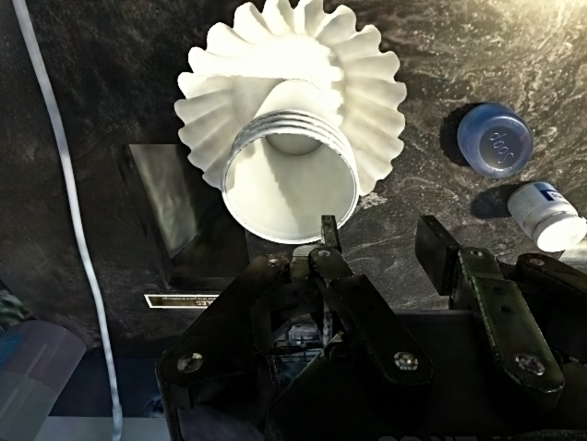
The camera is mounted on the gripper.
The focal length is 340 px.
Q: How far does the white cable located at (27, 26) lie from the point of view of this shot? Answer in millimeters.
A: 262 millimeters
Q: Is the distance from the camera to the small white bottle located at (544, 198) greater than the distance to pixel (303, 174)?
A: Yes
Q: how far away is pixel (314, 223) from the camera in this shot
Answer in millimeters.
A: 248 millimeters
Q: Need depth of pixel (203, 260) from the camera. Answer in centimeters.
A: 66.7 centimeters
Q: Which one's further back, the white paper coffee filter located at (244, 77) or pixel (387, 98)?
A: The white paper coffee filter located at (244, 77)
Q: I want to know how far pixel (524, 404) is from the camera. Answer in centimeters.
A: 6.6 centimeters
